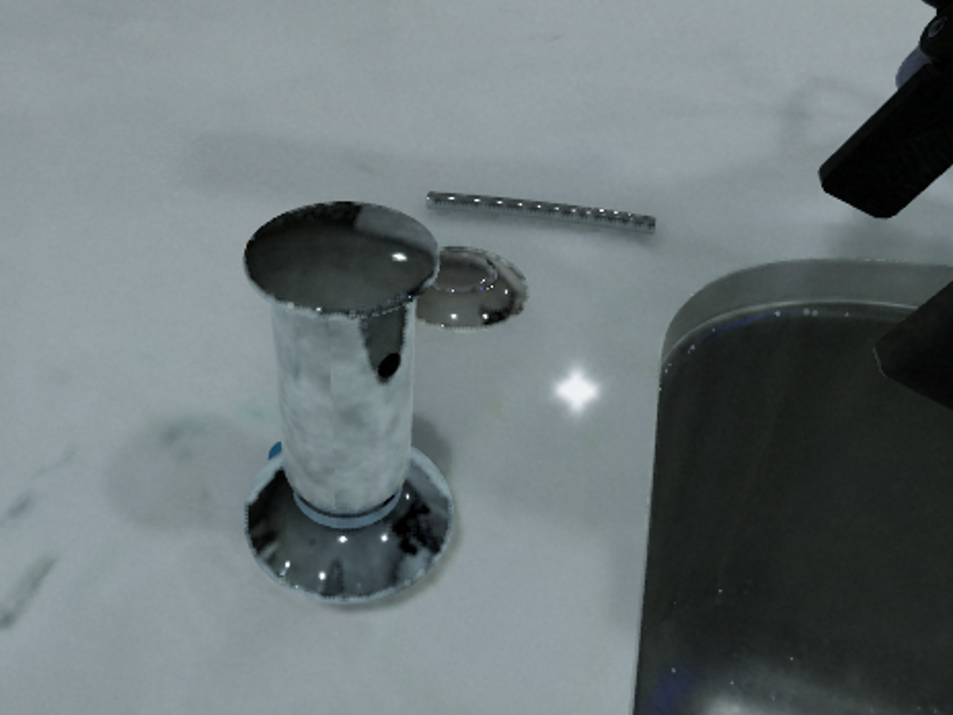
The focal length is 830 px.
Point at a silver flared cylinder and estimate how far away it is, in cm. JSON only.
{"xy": [331, 274], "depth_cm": 15.2}
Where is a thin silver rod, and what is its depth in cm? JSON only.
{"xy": [569, 212], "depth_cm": 31.5}
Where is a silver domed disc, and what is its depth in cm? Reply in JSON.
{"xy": [465, 280], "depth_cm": 27.6}
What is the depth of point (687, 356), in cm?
29.0
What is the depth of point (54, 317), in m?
0.274
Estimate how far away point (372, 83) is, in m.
0.435
